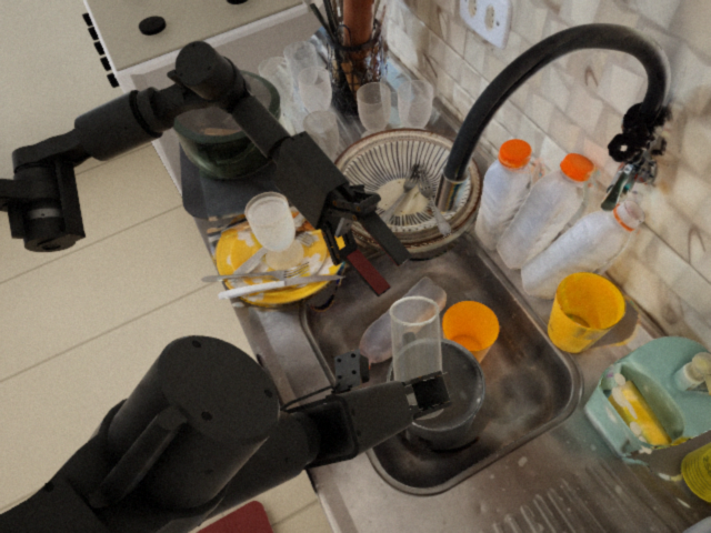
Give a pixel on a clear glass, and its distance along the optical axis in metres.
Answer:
(421, 335), 0.568 metres

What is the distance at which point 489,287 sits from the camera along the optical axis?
36.09 inches

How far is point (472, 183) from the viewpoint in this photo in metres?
0.916

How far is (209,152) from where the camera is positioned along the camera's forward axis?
879 mm

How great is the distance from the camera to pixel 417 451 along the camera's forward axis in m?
0.846

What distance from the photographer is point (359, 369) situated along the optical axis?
44.9cm

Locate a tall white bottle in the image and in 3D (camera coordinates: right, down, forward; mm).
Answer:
[550,197], at (283, -101, 744)

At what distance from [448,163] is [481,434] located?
1.798ft

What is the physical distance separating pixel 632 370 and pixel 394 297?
45.4cm

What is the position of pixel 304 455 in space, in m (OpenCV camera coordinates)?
(-0.034, 0.126, 0.341)

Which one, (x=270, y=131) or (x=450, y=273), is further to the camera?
(x=450, y=273)

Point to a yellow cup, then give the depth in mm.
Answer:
(573, 317), 816 mm

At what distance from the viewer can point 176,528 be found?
22.0cm

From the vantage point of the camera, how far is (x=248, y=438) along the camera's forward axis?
20.8cm

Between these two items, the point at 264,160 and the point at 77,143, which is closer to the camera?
the point at 77,143

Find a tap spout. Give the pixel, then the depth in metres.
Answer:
[559, 40], 0.409 metres

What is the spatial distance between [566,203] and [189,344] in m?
0.648

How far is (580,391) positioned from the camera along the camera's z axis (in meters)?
0.756

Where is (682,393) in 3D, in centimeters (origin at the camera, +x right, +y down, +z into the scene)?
(38.1, 14.8, 59.7)

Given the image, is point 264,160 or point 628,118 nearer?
point 628,118

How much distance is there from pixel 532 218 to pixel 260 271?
453 millimetres
